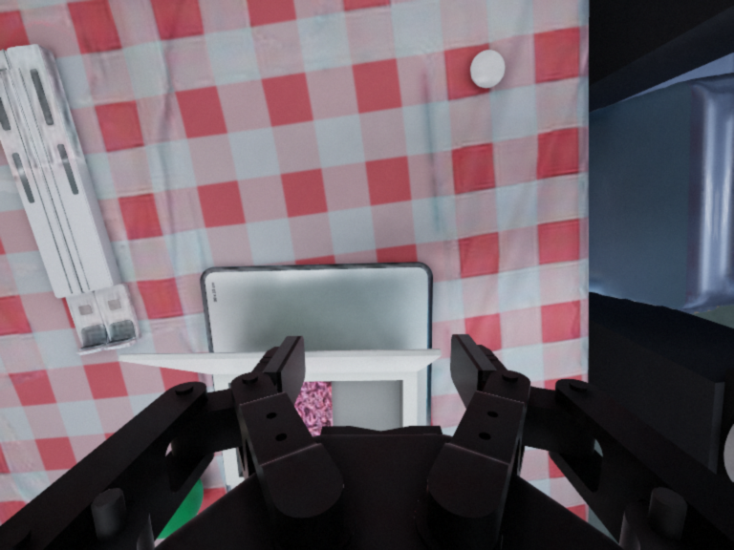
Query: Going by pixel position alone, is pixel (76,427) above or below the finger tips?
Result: below
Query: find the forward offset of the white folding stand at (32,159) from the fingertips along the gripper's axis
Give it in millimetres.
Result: 165 millimetres
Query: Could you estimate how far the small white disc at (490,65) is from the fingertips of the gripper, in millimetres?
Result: 270 millimetres
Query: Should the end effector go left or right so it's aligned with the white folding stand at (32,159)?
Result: left
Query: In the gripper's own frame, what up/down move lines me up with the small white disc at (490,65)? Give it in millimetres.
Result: up by 186 millimetres
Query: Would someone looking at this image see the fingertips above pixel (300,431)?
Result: yes
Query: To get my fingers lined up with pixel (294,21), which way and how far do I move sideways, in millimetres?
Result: left by 69 millimetres
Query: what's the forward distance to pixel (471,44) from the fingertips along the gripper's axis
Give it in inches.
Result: 7.1 inches
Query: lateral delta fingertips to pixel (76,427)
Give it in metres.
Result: left by 0.328 metres
